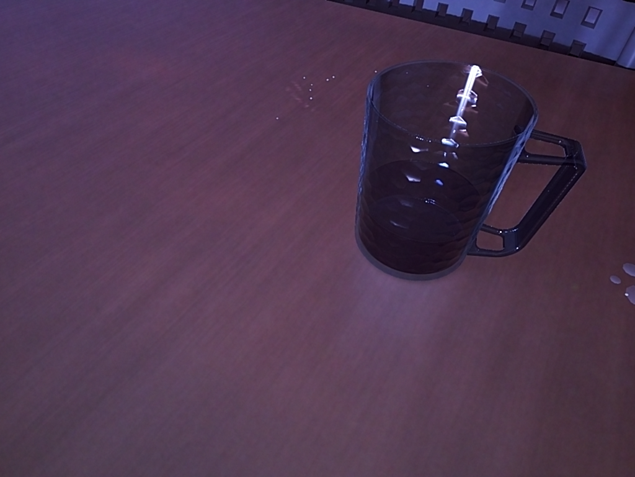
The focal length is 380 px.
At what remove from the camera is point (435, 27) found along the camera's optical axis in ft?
1.561

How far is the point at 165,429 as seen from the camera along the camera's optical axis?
0.172 metres

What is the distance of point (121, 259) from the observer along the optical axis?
0.235 metres

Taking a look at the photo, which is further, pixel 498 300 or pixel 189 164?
pixel 189 164

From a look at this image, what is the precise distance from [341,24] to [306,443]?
476 mm

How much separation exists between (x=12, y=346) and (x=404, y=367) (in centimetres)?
20.1

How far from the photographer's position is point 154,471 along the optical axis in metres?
0.161

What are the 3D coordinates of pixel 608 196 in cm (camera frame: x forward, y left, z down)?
(27.6, -21.0, -3.0)

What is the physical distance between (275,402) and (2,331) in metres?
0.152

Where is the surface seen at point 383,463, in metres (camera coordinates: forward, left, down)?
(0.164, -0.028, 0.096)

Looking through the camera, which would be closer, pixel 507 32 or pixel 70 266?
pixel 70 266

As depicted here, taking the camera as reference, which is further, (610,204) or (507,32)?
(507,32)

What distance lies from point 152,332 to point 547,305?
21.8cm

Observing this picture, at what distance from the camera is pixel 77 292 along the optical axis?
21.9cm

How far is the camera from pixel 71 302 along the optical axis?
0.214 meters

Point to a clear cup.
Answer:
[442, 139]

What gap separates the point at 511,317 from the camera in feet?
0.691

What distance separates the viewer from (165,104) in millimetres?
353
